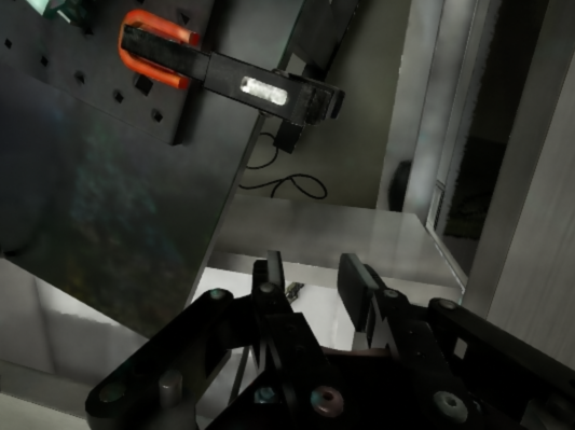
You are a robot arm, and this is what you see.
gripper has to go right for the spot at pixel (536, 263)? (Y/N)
Y.
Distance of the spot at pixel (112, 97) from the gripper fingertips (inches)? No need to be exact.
6 inches.
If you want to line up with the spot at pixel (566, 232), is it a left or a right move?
Right.
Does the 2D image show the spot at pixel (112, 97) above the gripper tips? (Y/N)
Y.
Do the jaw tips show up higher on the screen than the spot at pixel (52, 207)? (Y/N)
N.
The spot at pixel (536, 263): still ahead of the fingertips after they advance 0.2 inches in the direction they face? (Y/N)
Y.
